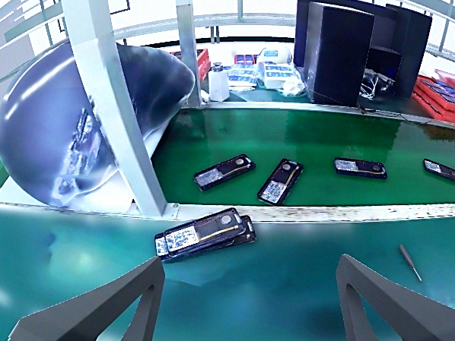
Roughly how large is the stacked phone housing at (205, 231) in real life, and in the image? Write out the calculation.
Physical size ≈ 13.5 cm
Edge pixels: (166, 245), (241, 219)
Apparent size = √((241 − 166)² + (245 − 219)²) = 79 px
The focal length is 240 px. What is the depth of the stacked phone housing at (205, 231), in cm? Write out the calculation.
Distance from the camera = focal length × physical size / apparent size = 240 × 13.5 / 79 = 41.0 cm
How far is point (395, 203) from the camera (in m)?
0.470
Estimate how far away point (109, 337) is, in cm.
27.6
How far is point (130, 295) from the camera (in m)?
0.077
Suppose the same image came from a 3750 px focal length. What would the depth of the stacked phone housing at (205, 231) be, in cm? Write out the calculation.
Distance from the camera = focal length × physical size / apparent size = 3750 × 13.5 / 79 = 640.8 cm
